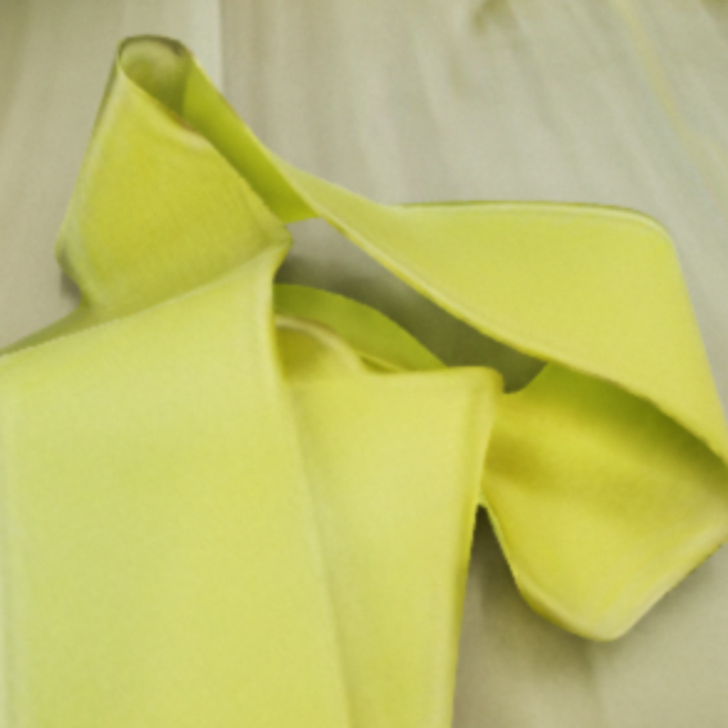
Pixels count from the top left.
Can you tell if the yellow resistance band at (x=261, y=711) is closer to the camera than the surface at (x=251, y=350)?
(A) Yes
(B) No
A
depth from camera for the surface at (x=481, y=1)
(A) 31 centimetres
(B) 55 centimetres
(C) 97 centimetres
A
For this photo, is the surface at (x=630, y=13) or the surface at (x=23, y=709) closer to the camera?
(A) the surface at (x=23, y=709)
(B) the surface at (x=630, y=13)
A
